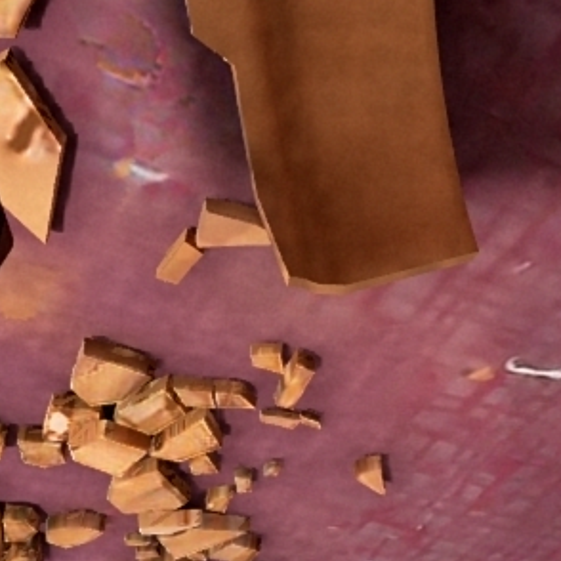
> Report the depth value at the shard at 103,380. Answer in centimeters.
16.4 cm.
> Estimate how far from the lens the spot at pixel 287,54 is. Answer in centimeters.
10.0 cm.
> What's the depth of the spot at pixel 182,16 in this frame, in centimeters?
11.3 cm.
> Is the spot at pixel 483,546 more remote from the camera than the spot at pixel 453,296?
Yes.
